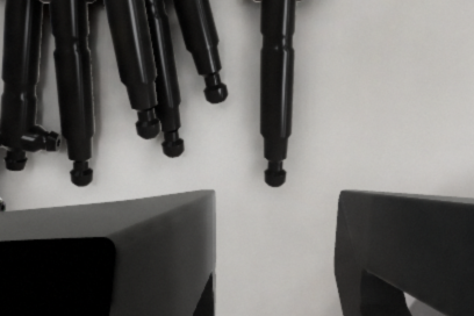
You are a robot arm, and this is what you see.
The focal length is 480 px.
Q1. Gripper pointing at the point at (159, 80) with under 5 centimeters of offset from its axis? (Y/N)
A1. Y

Q2. How far past the fingertips, in the pointing direction, is the black connector at (274, 11) (centimetres)? Leave out the unit.
A2. 4.2

Q3. how do i move the hand so it points straight at the point at (135, 37), left/right and up/down
I need it in centimetres.
A3. 2.7 left and 2.7 up

